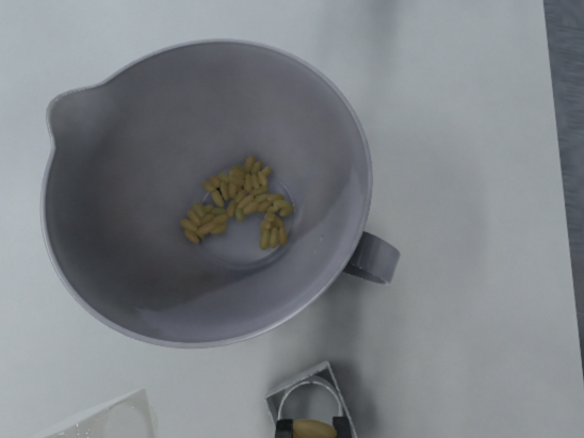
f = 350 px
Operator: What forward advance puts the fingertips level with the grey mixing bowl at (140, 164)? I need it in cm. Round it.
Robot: 15 centimetres
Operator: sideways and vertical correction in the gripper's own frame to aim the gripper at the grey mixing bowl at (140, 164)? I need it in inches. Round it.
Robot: 6 inches left, 5 inches up
